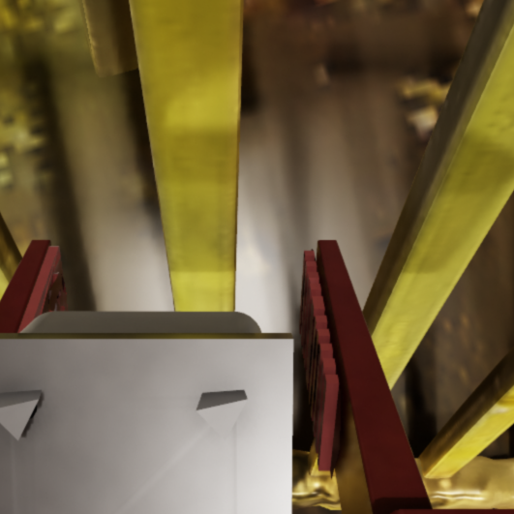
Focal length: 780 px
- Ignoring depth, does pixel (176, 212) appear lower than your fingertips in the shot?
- no
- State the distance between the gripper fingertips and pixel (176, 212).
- ~1.6 centimeters
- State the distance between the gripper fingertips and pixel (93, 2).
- ~23.6 centimeters
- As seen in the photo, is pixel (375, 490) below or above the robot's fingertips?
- below
